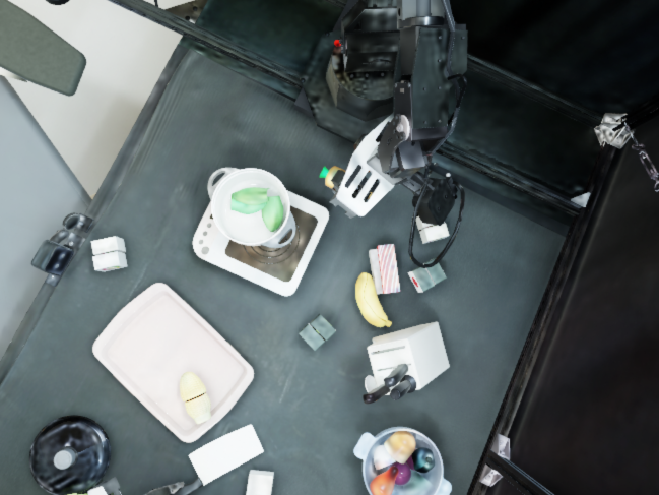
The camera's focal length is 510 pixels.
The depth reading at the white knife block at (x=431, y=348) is 29.9 inches.
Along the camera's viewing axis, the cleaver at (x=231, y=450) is 31.3 inches out.
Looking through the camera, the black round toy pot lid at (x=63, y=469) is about 29.8 inches away.
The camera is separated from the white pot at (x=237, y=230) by 31.6 inches.
